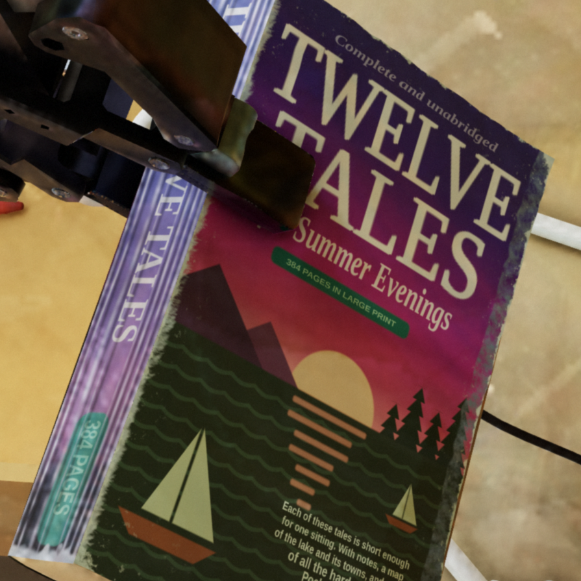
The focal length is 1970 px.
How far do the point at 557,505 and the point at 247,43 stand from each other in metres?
0.18

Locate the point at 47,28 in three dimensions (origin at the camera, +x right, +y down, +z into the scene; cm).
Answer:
(-5.2, -5.6, 42.3)

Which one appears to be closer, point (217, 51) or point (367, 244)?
point (217, 51)

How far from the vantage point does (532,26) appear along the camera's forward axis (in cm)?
67.8

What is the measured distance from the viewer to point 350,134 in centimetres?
52.7

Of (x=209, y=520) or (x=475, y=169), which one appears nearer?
(x=209, y=520)

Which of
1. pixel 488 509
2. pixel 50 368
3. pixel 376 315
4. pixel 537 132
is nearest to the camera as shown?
pixel 376 315

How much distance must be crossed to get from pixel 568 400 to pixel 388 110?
13.2 centimetres

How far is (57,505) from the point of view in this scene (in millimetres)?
473

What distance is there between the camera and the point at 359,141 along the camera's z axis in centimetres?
52.9

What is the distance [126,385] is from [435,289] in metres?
0.10

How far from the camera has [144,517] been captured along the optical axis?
1.549 ft

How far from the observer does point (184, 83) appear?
0.44m

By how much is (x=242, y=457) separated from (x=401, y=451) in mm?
51

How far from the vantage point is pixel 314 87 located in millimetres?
522

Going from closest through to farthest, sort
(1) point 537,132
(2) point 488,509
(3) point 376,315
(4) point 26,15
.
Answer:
1. (4) point 26,15
2. (3) point 376,315
3. (2) point 488,509
4. (1) point 537,132

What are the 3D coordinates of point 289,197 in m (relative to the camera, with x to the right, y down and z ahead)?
(0.000, -0.024, 0.502)

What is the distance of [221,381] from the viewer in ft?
1.61

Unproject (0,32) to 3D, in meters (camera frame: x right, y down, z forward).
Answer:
(-0.065, -0.058, 0.442)

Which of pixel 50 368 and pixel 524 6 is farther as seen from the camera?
pixel 50 368

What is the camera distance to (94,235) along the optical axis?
884 millimetres

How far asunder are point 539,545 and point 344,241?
0.14 meters

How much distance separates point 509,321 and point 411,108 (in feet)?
0.38
